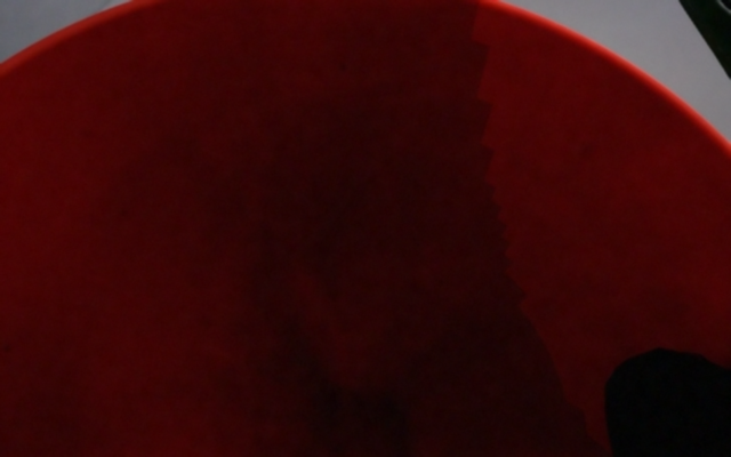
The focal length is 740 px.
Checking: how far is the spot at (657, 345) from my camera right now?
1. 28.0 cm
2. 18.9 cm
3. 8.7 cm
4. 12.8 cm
3
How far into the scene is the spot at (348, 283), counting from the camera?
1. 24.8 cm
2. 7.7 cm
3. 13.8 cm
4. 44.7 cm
3
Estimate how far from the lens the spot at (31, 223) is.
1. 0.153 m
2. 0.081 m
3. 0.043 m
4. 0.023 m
2
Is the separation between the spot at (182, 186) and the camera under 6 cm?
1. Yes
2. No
2
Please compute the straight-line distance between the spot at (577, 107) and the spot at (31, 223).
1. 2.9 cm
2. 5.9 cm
2
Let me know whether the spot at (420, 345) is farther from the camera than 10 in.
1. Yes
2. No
2
